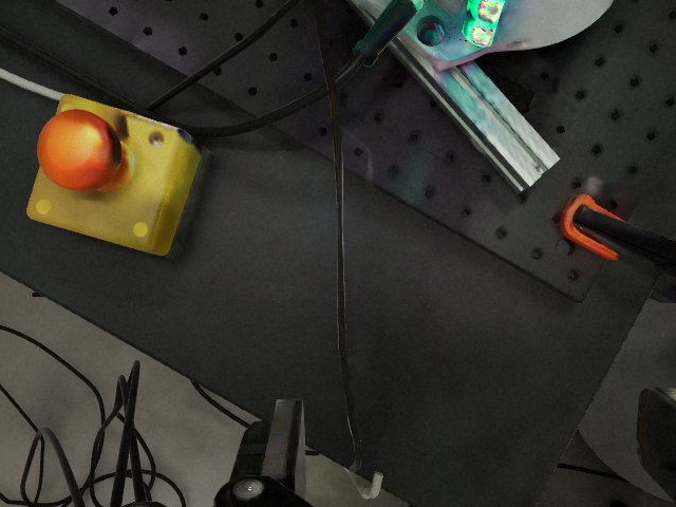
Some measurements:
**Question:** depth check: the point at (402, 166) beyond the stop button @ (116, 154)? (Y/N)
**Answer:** Y

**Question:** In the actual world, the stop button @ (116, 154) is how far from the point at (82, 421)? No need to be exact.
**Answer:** 38 in

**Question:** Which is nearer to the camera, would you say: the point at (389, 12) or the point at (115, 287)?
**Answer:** the point at (389, 12)

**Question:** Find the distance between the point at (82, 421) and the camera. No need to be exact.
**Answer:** 43 in

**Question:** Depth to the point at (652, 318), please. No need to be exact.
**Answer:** 43 in

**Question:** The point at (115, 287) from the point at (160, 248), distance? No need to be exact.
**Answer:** 2 in

